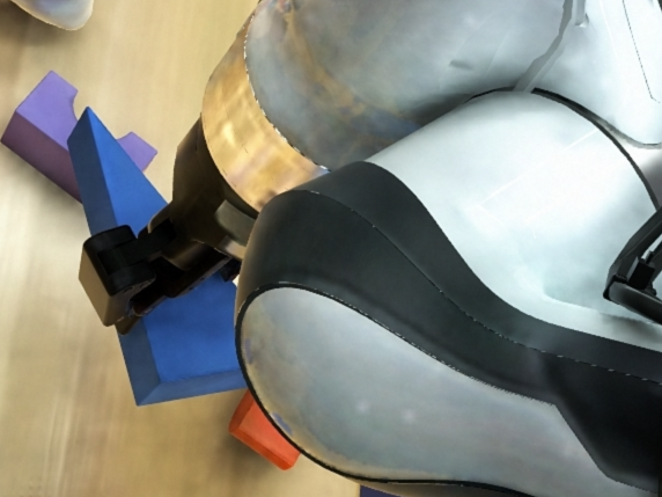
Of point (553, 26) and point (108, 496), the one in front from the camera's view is point (553, 26).
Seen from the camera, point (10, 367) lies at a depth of 76 cm.
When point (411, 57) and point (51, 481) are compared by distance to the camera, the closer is point (411, 57).
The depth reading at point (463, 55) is 45 cm.
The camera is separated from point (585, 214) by 43 cm.
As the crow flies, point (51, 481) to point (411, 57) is 38 cm.
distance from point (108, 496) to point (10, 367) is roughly 9 cm
